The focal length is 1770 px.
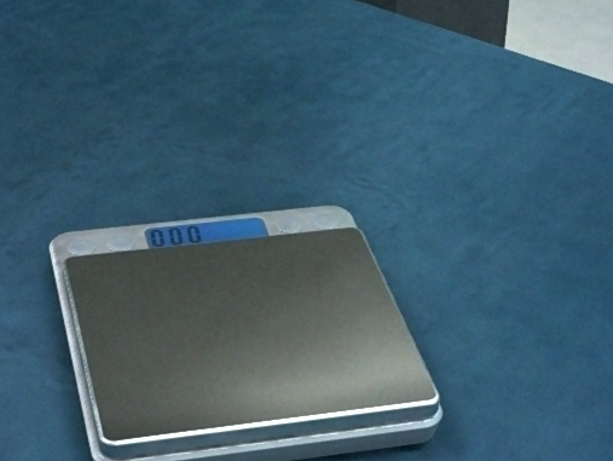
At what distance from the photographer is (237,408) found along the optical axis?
513 millimetres

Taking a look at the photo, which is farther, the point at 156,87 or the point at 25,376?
the point at 156,87

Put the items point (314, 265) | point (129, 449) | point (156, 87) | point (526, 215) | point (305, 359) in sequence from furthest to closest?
point (156, 87), point (526, 215), point (314, 265), point (305, 359), point (129, 449)

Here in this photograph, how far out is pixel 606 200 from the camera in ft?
2.12

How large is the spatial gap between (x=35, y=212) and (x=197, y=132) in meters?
0.08

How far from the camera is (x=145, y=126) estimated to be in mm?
682

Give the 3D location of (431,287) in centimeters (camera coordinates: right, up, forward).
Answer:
(4.2, -1.9, 59.8)

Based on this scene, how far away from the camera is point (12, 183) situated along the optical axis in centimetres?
64.5

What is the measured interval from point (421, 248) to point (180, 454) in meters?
0.15

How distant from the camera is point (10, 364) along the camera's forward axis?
557 mm

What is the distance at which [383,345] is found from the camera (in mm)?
540

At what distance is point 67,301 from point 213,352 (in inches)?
2.32

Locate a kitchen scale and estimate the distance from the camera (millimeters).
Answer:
(272, 335), 543 millimeters

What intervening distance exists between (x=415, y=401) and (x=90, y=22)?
30.0 centimetres

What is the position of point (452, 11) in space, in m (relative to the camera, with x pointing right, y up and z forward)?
(0.080, 0.120, 0.971)

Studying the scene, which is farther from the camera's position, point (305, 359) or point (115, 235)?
point (115, 235)

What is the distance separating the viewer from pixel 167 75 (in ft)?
2.35

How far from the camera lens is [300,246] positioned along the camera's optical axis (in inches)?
23.01
